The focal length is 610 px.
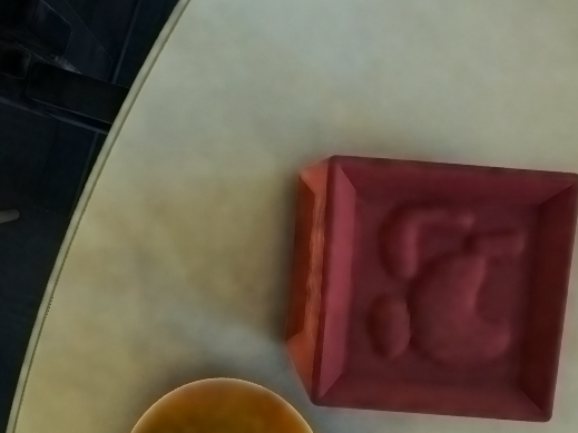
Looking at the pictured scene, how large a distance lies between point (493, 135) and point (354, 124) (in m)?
0.041

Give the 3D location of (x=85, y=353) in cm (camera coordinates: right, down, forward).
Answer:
(-6.3, 4.2, 18.0)

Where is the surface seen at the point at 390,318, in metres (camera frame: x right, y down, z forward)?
(0.022, 0.022, 0.134)

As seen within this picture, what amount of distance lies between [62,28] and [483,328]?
0.229 meters

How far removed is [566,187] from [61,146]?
1.082 meters

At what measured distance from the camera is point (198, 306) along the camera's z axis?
18.3 cm

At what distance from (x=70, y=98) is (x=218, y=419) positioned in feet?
0.572

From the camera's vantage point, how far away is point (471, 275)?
0.445 feet

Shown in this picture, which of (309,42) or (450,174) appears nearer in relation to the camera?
(450,174)

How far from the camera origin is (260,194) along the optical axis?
0.604 feet

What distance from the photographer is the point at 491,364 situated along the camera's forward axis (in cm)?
13.9

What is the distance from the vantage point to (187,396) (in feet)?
0.498

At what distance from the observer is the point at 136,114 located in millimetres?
180

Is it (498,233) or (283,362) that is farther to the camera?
(283,362)

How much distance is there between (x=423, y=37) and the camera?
187 millimetres

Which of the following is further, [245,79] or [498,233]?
[245,79]

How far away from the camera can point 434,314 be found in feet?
0.441
